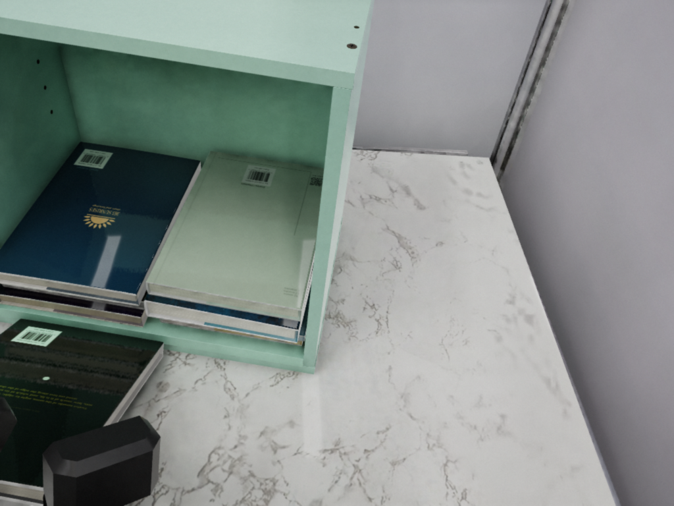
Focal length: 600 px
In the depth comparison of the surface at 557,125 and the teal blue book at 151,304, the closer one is the teal blue book at 151,304.
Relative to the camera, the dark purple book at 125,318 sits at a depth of 0.607 m.
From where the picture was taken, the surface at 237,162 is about 0.711 m away.
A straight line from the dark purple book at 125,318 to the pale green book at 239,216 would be 0.157 m long.
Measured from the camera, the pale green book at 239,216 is 0.645 m away.
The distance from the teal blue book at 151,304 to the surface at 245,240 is 0.114 m.
